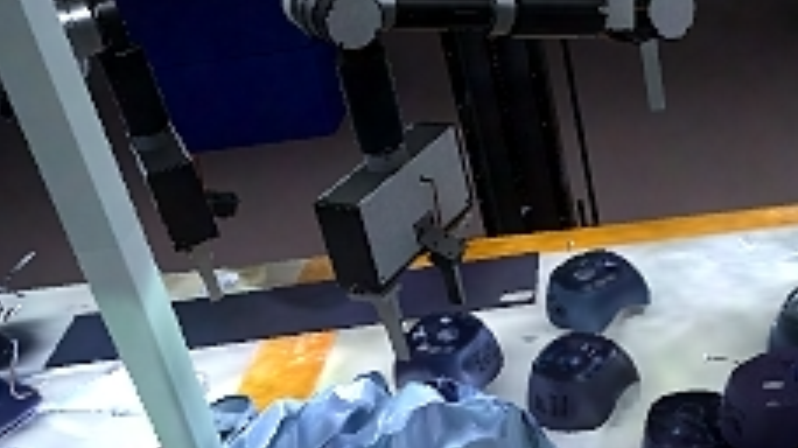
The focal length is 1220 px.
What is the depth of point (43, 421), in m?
1.186
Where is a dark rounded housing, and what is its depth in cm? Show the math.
Position in the image: (589, 362)
Edges: (539, 353), (611, 411)
Size in the image = √((611 - 539)² + (411 - 353)²) = 92 px
True size ≈ 8.2 cm
Depth = focal length × true size / size in the image = 1220 × 8.2 / 92 = 108.7 cm
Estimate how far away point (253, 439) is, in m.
0.927
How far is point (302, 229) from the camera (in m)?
3.088
